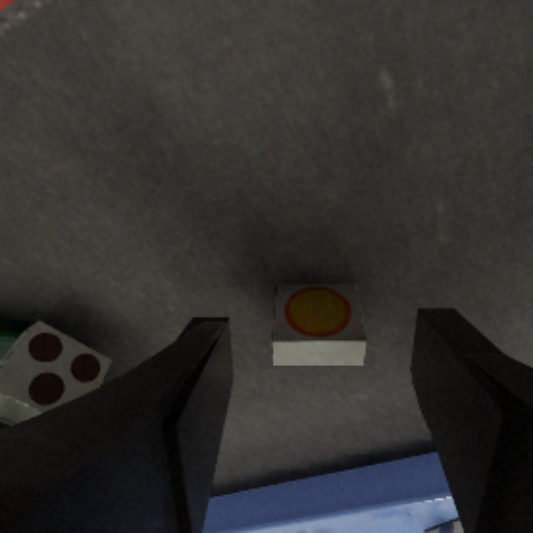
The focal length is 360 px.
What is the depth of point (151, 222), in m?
0.117
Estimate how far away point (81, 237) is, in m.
0.121
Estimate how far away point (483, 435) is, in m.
0.062
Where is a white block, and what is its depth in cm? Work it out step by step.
Pixel: (314, 329)
Endpoints: (273, 325), (363, 325)
Size in the image = 363 - 273 = 90 px
Physical size ~ 2.9 cm
Depth = focal length * physical size / size in the image = 360 * 2.9 / 90 = 11.6 cm
